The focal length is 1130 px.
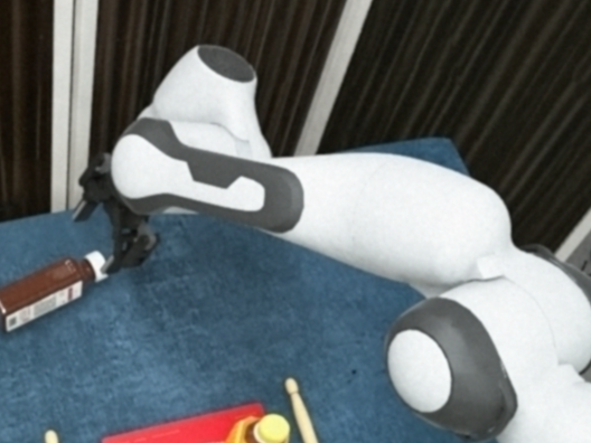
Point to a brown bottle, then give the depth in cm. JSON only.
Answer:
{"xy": [25, 297], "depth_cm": 142.5}

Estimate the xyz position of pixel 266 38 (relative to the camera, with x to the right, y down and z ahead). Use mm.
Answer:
(-45, -282, 1751)

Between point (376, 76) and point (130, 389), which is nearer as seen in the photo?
point (130, 389)

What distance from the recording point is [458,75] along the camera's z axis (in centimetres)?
190.0

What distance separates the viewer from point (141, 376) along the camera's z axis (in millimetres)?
1465

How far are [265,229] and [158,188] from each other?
0.14 metres

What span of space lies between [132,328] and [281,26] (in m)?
0.54

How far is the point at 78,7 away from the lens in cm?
136.3

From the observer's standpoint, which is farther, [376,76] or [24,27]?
[376,76]

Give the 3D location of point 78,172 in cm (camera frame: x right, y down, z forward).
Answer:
(-32.2, -7.3, 166.2)

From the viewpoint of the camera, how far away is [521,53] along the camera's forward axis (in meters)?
1.82

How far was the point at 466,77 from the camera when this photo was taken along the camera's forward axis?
6.237 feet

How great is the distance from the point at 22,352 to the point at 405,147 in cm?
66.6

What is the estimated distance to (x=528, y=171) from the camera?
2034mm

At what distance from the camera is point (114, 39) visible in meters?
1.48

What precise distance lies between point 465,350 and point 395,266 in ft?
0.43

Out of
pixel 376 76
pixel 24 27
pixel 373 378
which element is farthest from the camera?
pixel 376 76

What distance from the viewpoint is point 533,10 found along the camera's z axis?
5.716ft
